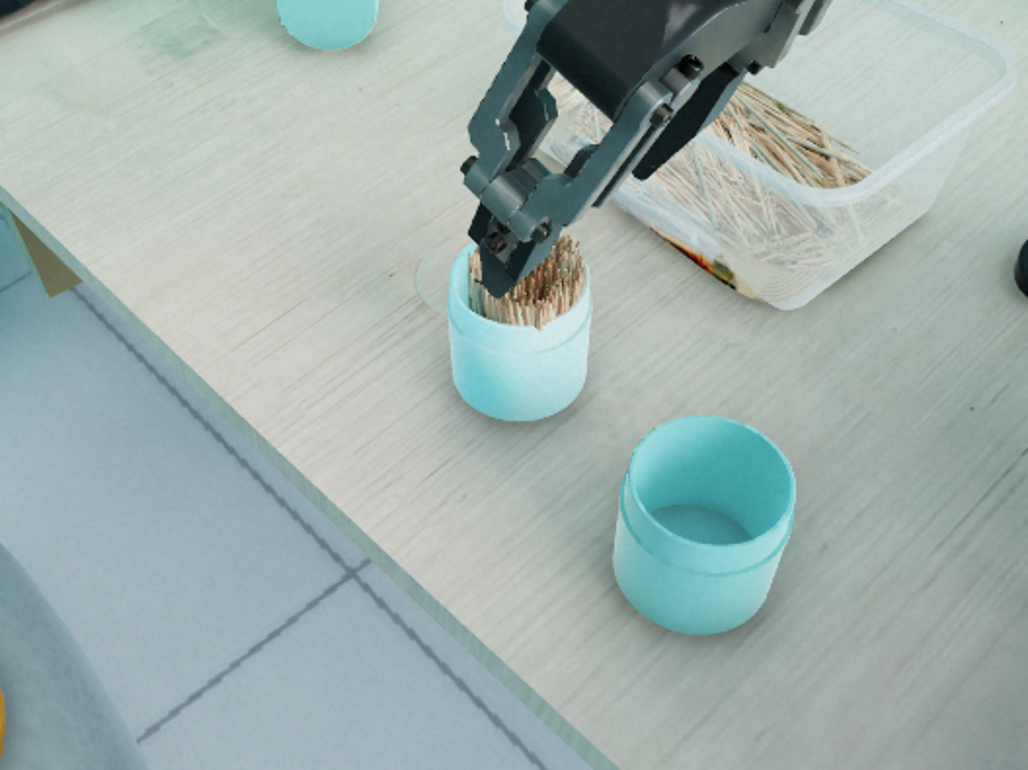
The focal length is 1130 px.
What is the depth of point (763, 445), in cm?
34.7
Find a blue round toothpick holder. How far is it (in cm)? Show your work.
Pixel: (488, 375)
Edges: (448, 327), (589, 340)
Span in the image = √((589 - 448)² + (340 - 327)²) = 142 px
Actual span ≈ 5.0 cm
Distance = focal length × actual span / span in the image = 1130 × 5.0 / 142 = 39.8 cm
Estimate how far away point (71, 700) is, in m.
0.427
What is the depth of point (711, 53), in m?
0.273
